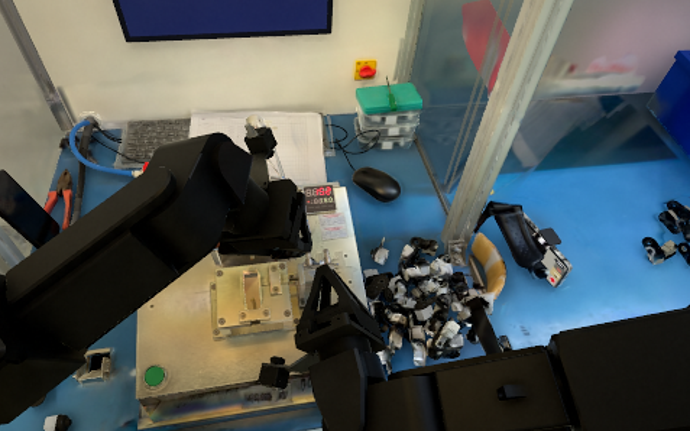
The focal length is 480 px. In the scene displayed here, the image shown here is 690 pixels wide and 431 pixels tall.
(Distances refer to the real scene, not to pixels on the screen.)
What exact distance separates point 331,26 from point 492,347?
0.70 m

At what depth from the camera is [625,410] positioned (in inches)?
13.75

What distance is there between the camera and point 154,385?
2.038ft

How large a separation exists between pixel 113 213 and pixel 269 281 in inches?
11.50

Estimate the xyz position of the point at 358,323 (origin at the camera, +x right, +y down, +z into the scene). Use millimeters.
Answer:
(14, 115, 509)

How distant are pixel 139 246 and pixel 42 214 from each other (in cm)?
62.9

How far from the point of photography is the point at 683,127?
1.16 meters

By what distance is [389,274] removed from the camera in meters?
0.87

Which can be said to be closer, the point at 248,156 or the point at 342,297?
the point at 248,156

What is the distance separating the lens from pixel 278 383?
527 mm

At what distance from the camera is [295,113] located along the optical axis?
1.14m

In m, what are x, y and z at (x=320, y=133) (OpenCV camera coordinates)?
(-0.057, -0.187, 1.101)

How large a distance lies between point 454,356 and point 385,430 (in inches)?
15.36

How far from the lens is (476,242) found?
913 millimetres

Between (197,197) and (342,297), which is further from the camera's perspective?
(342,297)

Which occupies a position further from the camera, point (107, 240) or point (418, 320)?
point (418, 320)

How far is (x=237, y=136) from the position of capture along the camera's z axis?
1.08 metres

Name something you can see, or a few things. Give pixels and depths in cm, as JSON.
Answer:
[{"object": "metal machine", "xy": [232, 287], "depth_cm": 62.9}, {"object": "green box", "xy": [371, 100], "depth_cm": 103.2}, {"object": "orange handled pliers", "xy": [49, 204], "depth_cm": 93.6}, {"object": "small plastic component", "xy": [440, 313], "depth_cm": 80.8}, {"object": "black mouse", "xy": [379, 190], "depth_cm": 99.2}]
